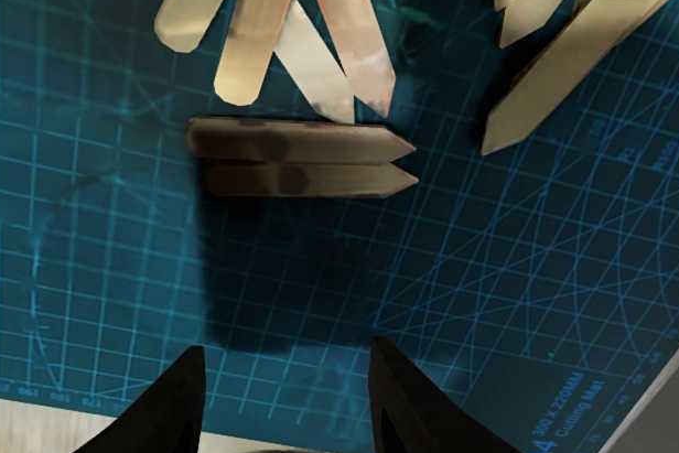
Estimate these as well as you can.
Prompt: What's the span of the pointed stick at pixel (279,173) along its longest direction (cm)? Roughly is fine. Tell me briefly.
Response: Roughly 6 cm.

